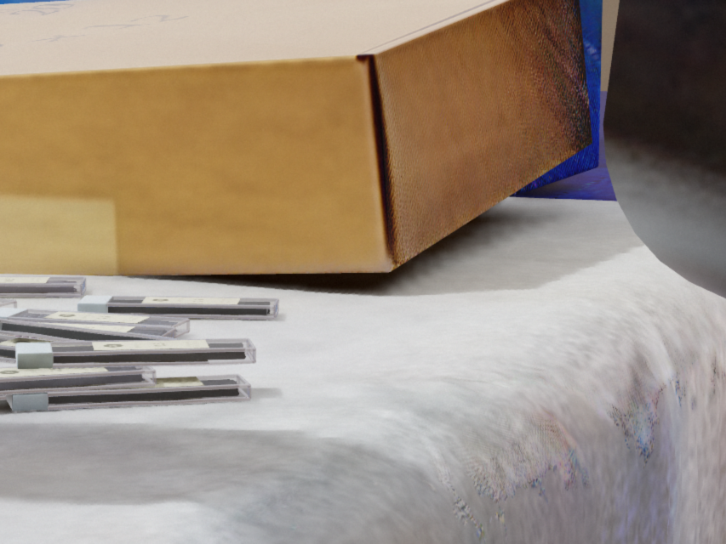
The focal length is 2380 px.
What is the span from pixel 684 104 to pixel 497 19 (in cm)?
67.2

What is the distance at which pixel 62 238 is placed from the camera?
38.40 inches

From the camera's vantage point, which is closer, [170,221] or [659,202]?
[659,202]

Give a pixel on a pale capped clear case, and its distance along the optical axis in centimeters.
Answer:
[134,348], 73.5 centimeters

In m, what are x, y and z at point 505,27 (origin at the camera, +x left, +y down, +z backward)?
(-0.063, -0.107, -1.044)

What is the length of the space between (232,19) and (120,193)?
0.493 ft

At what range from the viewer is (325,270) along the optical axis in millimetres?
934

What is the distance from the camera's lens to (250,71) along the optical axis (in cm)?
92.8

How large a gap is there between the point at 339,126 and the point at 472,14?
11.6cm

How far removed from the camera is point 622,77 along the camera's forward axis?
39.7cm

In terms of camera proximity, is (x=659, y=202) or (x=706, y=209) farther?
(x=659, y=202)

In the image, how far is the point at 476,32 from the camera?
1.008 meters

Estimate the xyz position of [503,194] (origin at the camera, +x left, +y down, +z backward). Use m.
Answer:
(-0.062, -0.034, -1.048)

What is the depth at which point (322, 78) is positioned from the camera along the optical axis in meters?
0.917

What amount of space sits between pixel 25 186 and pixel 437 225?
169 millimetres

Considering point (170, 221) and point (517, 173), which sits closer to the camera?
point (170, 221)

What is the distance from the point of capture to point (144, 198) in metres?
0.957

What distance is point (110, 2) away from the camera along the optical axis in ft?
3.973
